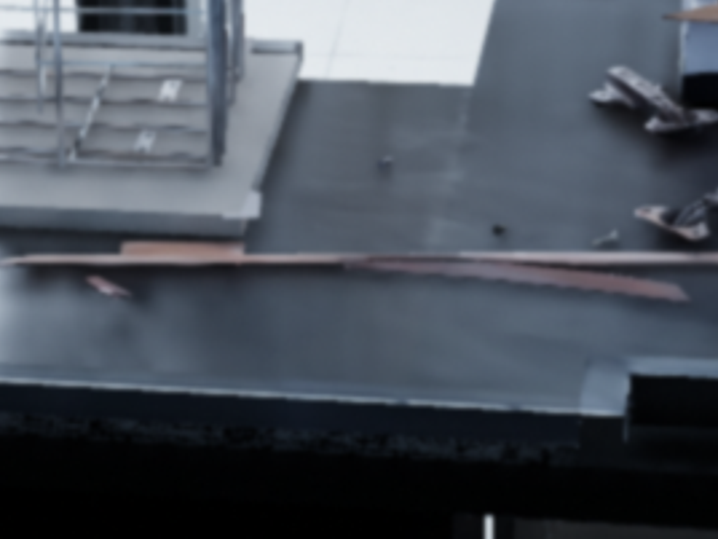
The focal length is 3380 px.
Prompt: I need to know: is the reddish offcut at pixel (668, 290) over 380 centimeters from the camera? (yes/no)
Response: No.

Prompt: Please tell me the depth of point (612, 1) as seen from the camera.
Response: Approx. 285 centimeters.

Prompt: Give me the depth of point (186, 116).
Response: Approx. 259 centimeters.

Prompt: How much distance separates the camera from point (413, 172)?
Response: Approx. 254 centimeters.

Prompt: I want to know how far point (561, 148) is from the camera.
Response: Approx. 258 centimeters.

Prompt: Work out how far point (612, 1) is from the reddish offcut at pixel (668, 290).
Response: Approx. 56 centimeters.

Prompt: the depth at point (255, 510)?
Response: Approx. 218 centimeters.

